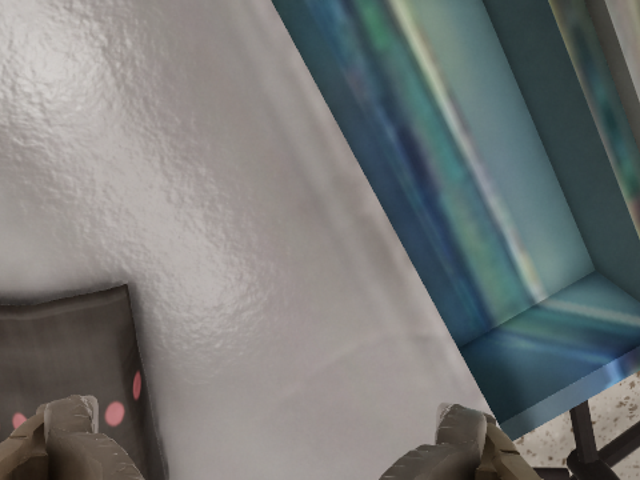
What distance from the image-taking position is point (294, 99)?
8.83 inches

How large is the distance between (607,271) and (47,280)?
0.432m

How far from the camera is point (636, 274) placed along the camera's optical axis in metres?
0.493

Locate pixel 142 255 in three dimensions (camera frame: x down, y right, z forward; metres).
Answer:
(0.005, -0.057, 0.232)

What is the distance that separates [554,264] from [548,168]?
7.6 cm

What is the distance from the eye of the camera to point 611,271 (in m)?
0.537

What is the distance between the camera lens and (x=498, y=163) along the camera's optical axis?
1.715ft

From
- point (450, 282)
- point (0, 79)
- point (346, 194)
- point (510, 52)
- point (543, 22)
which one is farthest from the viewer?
point (450, 282)

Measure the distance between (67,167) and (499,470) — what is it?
14.9 centimetres

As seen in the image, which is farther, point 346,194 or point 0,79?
point 346,194

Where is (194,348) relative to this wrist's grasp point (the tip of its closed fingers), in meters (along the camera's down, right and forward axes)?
(-0.016, -0.029, 0.050)

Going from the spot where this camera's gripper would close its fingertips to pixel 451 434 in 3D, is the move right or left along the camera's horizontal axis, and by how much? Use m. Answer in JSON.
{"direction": "right", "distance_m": 0.041}

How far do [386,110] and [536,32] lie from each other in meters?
0.108

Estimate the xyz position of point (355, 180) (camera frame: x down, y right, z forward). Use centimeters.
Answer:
(-1.9, 1.1, 23.7)

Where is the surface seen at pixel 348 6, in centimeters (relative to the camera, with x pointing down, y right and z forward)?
(-14.7, 1.8, 46.5)

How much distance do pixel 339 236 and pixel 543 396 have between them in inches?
11.84

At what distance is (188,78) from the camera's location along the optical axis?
216 millimetres

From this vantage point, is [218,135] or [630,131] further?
[630,131]

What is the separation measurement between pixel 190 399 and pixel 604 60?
0.297 meters

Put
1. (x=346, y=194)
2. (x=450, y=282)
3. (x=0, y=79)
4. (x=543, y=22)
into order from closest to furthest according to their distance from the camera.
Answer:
(x=0, y=79), (x=346, y=194), (x=543, y=22), (x=450, y=282)

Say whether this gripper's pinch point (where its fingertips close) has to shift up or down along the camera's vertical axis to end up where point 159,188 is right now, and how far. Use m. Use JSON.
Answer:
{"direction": "up", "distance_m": 0.069}

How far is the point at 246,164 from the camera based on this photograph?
22.9 cm

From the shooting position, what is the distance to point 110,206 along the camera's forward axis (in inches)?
8.85

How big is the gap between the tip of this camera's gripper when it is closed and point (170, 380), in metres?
0.065

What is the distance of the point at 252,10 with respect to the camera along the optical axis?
0.213 m

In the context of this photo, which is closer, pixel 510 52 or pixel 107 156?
pixel 107 156

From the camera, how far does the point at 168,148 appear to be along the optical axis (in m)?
0.222
